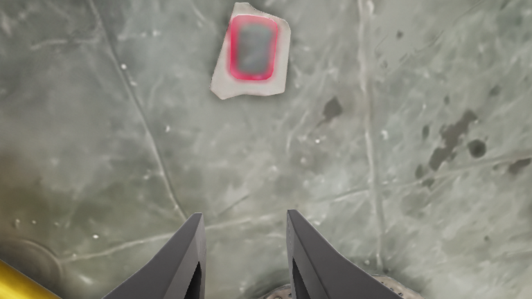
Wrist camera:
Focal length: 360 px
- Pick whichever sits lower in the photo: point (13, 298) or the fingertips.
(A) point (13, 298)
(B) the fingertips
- (A) point (13, 298)
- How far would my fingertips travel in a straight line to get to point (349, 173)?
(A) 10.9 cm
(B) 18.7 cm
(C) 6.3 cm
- (A) 10.9 cm
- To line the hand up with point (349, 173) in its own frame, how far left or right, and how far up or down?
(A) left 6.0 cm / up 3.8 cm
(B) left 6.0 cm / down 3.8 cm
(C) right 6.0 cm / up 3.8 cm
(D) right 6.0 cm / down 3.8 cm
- (D) right 6.0 cm / down 3.8 cm
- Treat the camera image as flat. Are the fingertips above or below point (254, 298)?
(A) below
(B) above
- (B) above
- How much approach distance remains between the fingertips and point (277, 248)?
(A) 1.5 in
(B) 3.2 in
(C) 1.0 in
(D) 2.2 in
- (B) 3.2 in
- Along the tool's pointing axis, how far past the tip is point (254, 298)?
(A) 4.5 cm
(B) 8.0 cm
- (B) 8.0 cm
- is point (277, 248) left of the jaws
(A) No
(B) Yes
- (A) No
